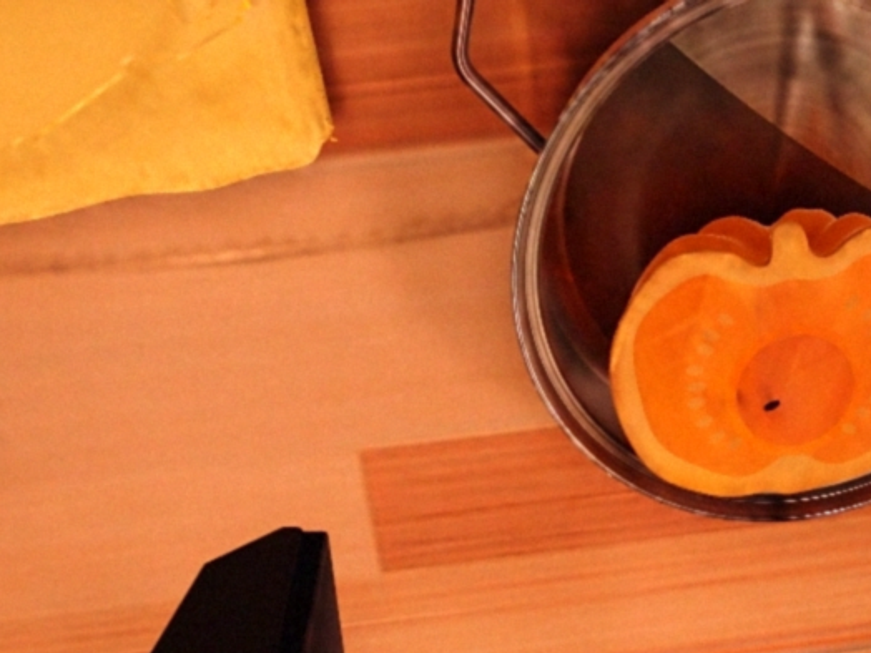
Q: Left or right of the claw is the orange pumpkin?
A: right
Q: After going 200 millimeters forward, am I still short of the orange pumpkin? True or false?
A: false
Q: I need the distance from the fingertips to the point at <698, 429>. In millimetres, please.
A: 101 millimeters
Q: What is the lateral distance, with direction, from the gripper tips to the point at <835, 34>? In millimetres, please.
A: right by 42 millimeters
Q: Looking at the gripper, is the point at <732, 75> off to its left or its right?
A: right
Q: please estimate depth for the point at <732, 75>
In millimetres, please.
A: 217 millimeters
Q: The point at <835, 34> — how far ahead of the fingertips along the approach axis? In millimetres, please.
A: 130 millimeters
